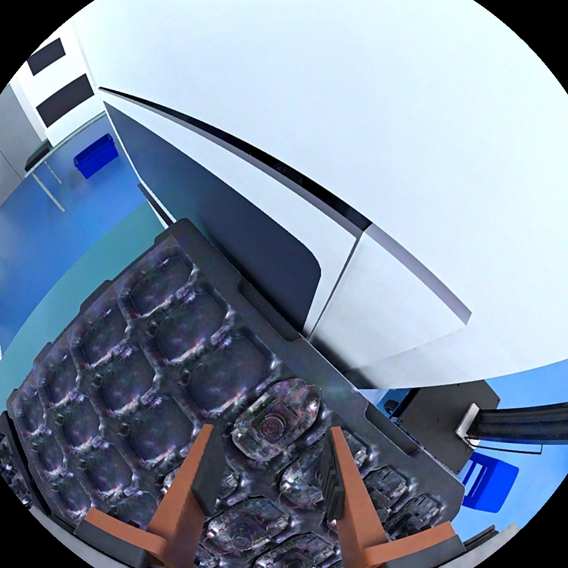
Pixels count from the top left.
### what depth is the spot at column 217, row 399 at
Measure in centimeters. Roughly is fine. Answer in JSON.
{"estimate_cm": 16}

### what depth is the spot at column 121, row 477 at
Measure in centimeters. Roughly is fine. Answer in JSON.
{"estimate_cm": 12}

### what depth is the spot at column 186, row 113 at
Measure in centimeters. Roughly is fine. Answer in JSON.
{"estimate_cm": 11}

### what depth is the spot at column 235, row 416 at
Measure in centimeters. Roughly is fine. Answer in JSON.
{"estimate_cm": 15}

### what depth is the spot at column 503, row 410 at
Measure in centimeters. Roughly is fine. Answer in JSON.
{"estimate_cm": 57}

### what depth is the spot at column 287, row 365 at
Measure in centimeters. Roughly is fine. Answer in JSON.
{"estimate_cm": 16}

